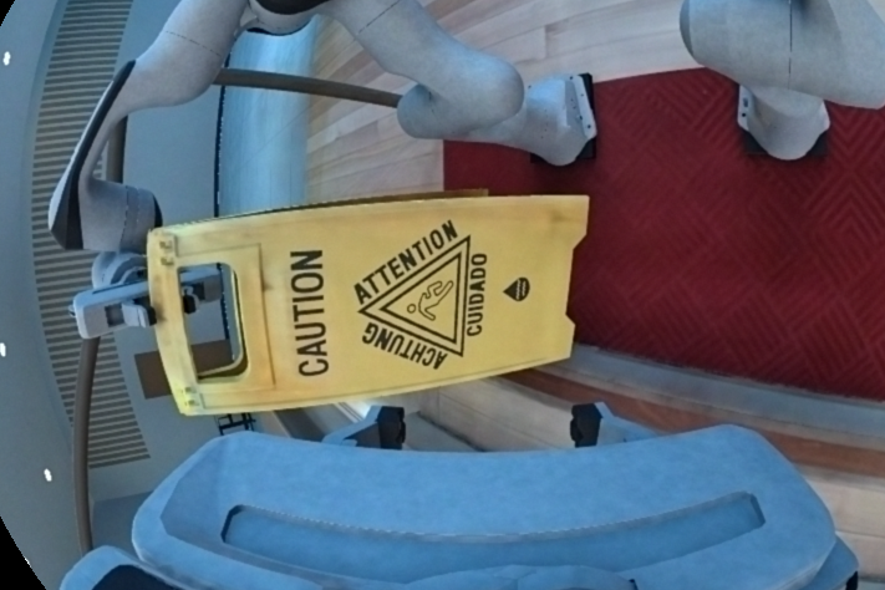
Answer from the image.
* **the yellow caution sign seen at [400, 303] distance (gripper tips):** 291 millimeters
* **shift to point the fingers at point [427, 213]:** 60 millimeters left, then 99 millimeters up
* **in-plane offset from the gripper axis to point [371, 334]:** 127 millimeters left, then 41 millimeters down
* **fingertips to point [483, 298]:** 348 millimeters
